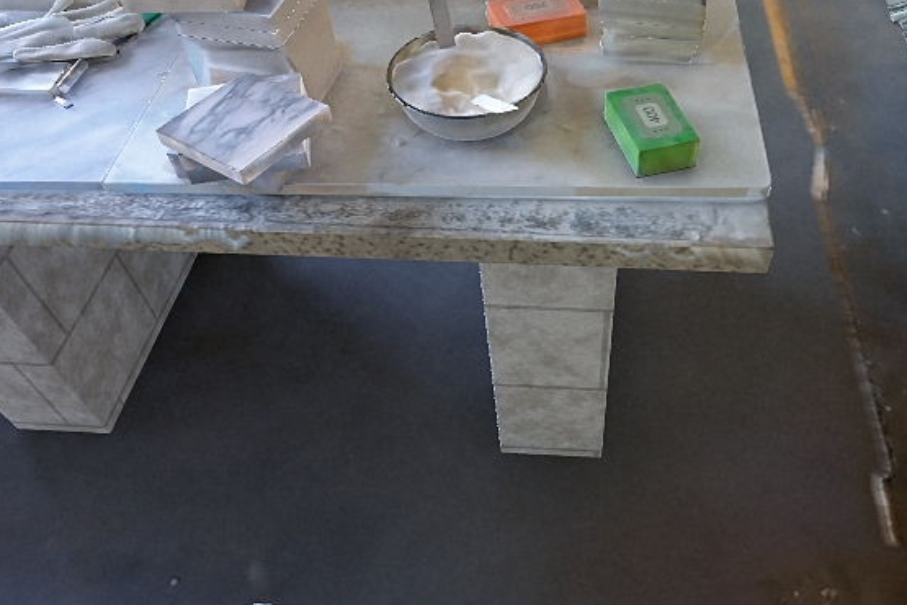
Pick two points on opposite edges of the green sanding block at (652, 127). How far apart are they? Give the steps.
Actual size: about 6.3 cm
Edge pixels: (619, 146), (681, 112)
Size in pixels = sqrt((681 - 619)^2 + (146 - 112)^2) = 71 px
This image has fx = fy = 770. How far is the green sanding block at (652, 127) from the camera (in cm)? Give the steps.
Distance from the camera = focal length * actual size / size in pixels = 770 * 6.3 / 71 = 68.3 cm
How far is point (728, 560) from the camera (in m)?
1.320
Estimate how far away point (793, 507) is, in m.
1.378
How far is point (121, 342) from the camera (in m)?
1.522
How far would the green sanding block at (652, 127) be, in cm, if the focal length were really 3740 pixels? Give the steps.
Distance from the camera = focal length * actual size / size in pixels = 3740 * 6.3 / 71 = 331.9 cm
